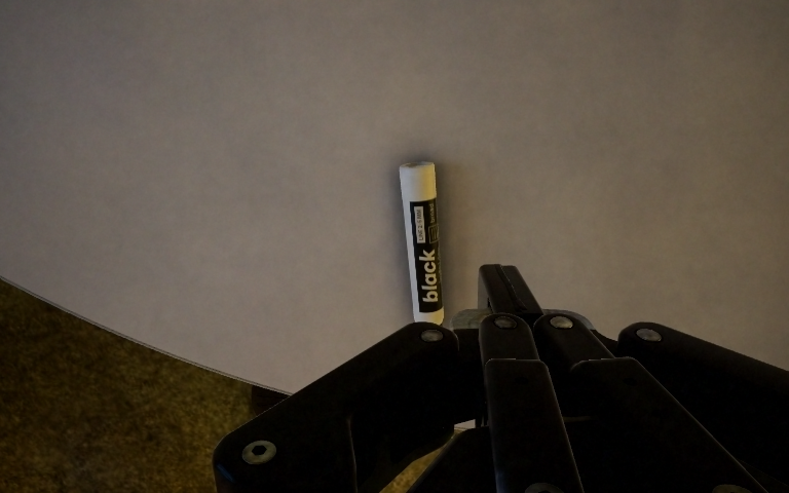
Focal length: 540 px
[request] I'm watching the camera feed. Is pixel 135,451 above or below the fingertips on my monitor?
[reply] below
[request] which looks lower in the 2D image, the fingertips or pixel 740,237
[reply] the fingertips
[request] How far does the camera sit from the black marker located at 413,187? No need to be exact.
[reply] about 0.28 metres
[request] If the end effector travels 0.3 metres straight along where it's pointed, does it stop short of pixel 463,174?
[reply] no
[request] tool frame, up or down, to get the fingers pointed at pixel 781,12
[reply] up
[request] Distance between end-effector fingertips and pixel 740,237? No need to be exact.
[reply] about 0.21 metres
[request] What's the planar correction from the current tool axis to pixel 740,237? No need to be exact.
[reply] right 0.16 metres; down 0.03 metres
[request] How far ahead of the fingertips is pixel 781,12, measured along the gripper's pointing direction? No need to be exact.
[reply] about 0.13 metres
